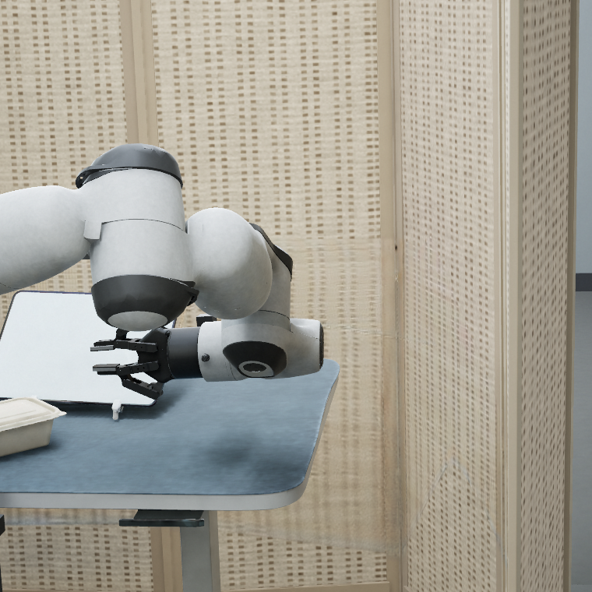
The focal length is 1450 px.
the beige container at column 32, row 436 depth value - 2.20m
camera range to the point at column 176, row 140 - 3.01m
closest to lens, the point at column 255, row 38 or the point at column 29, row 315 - the point at column 29, row 315
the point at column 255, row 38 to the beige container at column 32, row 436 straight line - 1.11m
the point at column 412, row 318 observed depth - 3.03m
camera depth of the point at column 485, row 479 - 2.76m
